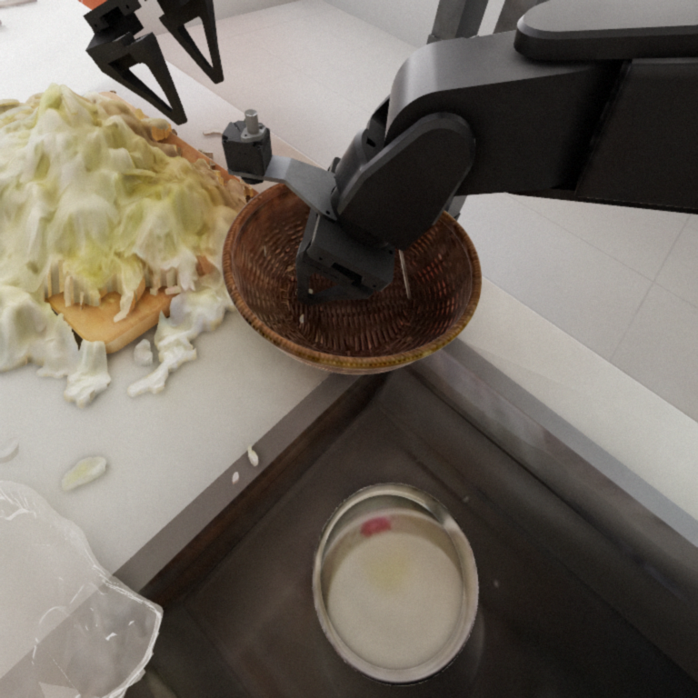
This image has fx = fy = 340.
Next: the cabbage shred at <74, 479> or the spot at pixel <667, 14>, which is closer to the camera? It's the spot at pixel <667, 14>.
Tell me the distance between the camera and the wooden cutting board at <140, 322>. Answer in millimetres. It's about 306 mm away.
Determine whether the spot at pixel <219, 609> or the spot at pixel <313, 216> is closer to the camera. The spot at pixel <313, 216> is closer.
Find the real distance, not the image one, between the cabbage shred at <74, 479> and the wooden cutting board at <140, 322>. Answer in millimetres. Around 134 mm, point to point.
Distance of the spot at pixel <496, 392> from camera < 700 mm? Yes
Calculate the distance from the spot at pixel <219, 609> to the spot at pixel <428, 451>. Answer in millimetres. It comes to 318 mm.
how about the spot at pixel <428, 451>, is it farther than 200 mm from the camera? Yes
